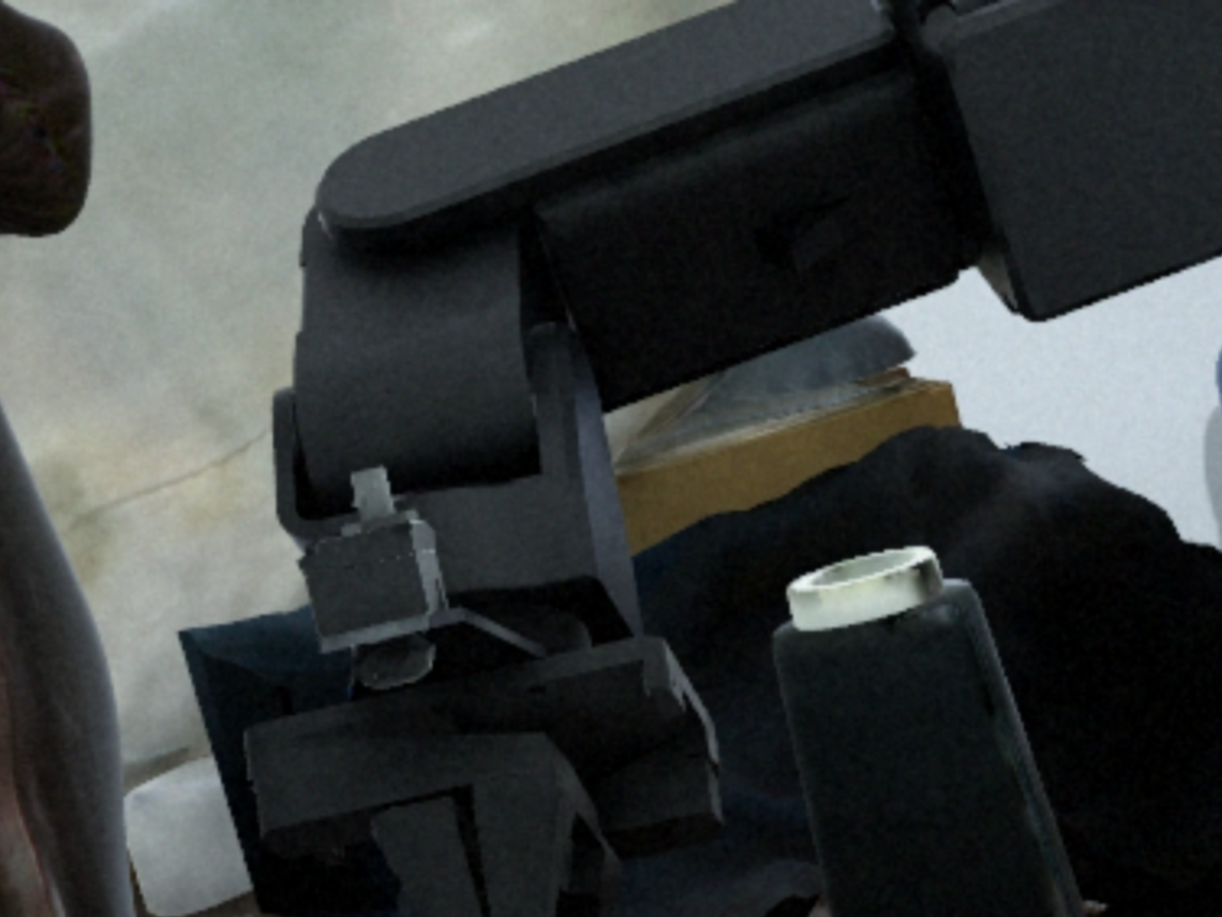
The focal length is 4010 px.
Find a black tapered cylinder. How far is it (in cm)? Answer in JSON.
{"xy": [940, 853], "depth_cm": 84.2}
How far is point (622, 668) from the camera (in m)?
0.920
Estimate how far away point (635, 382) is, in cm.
102.4
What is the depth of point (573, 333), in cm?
97.9
